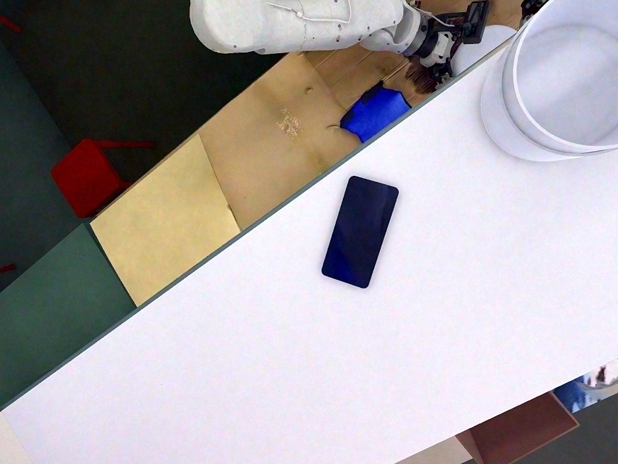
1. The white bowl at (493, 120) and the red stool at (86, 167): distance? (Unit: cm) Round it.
160 cm
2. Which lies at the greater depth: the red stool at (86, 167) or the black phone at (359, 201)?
The red stool
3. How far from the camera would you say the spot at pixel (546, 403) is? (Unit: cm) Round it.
70 cm
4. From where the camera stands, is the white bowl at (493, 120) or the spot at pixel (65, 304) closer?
The white bowl at (493, 120)
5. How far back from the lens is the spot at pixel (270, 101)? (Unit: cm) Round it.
93 cm
